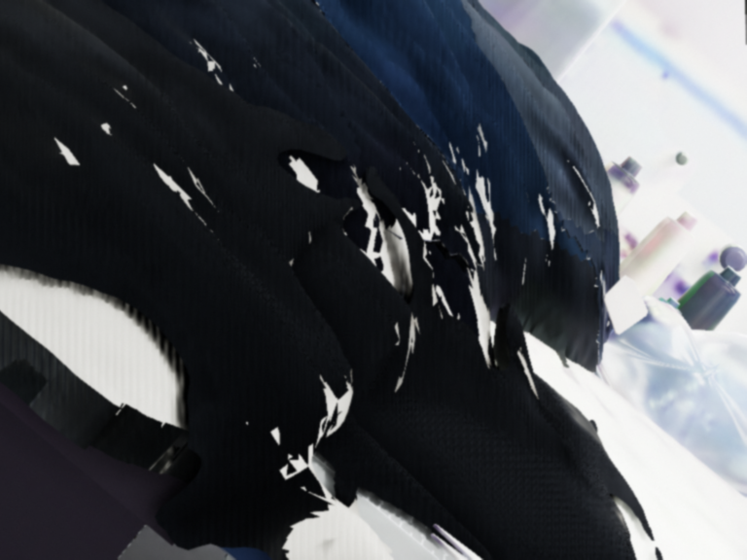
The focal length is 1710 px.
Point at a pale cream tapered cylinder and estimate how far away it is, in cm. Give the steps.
Pixel: (654, 265)
Endpoints: (645, 237), (677, 264)
Apparent size = sqrt((677 - 645)^2 + (264 - 237)^2) = 42 px
Actual size: about 3.3 cm
Depth = focal length * actual size / apparent size = 1710 * 3.3 / 42 = 134.4 cm
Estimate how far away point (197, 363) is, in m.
0.564
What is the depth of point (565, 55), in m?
1.544
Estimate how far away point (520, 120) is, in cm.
106.4
